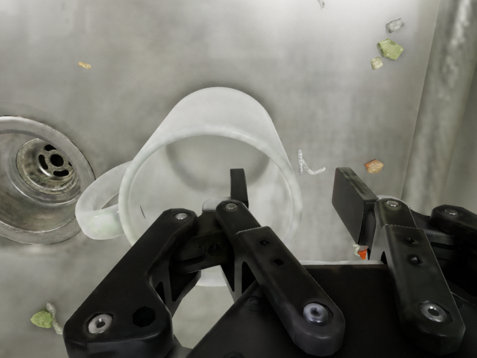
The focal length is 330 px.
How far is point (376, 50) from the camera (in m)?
0.219
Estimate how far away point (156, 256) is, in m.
0.097
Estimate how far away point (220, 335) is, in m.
0.075
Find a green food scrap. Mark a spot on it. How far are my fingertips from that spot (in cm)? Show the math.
Where the fingertips would meet: at (288, 183), depth ≈ 17.2 cm
Green food scrap: at (388, 47), depth ≈ 21.6 cm
Ahead = object depth - fingertip depth = 21.6 - 17.2 = 4.4 cm
Right of the fingertips ≈ 7.3 cm
Down from the fingertips ≈ -8.5 cm
Distance = sqrt(ahead^2 + right^2 + down^2) = sqrt(4.4^2 + 7.3^2 + (-8.5)^2) = 12.0 cm
